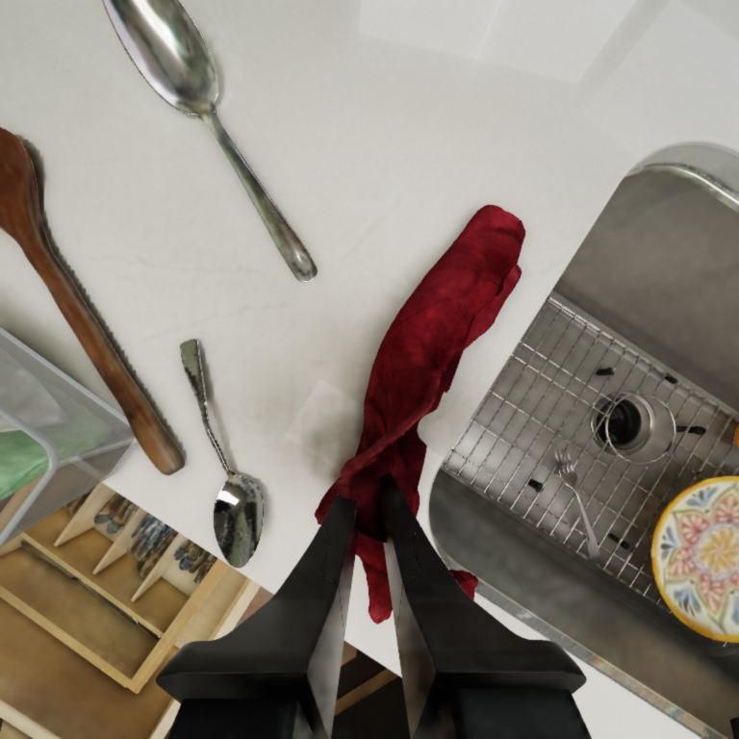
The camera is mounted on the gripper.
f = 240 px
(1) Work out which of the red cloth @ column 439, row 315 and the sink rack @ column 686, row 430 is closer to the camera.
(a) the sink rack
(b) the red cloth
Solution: b
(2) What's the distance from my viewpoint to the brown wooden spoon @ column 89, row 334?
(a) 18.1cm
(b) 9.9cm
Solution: a
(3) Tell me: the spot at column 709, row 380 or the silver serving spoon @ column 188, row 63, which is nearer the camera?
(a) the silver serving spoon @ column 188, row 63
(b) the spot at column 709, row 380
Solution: a
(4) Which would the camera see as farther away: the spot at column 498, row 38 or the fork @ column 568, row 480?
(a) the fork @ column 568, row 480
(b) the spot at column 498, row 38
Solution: a
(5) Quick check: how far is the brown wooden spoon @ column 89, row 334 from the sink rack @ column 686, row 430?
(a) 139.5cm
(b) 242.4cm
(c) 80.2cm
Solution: c
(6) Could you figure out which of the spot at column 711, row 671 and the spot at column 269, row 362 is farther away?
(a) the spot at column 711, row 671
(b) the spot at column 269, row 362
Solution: a
